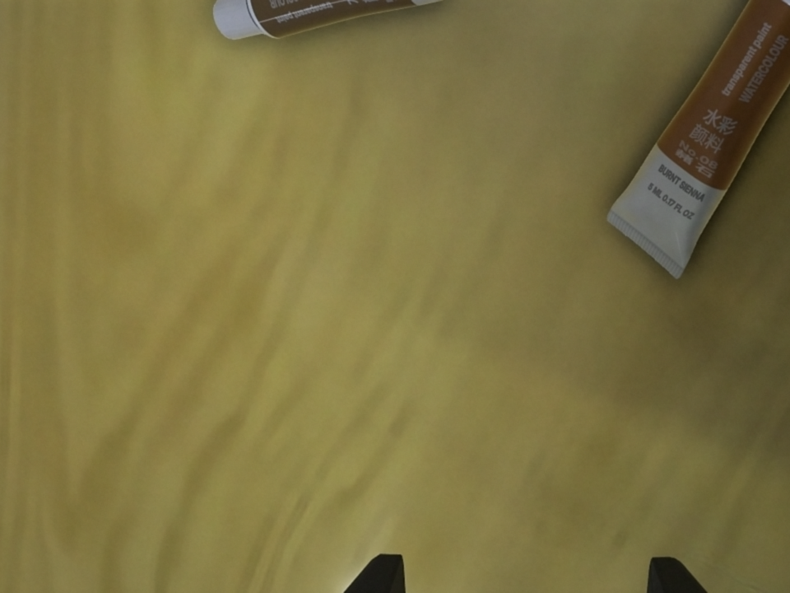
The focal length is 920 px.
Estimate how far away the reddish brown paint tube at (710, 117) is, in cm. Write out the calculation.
Real size ~ 1.4 cm
Edges: (684, 102), (753, 142)
Size in the image = sqrt((753 - 684)**2 + (142 - 102)**2) = 80 px
Depth = focal length * real size / size in the image = 920 * 1.4 / 80 = 16.1 cm
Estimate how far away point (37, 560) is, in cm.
31.1
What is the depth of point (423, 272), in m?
0.203
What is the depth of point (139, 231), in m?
0.232
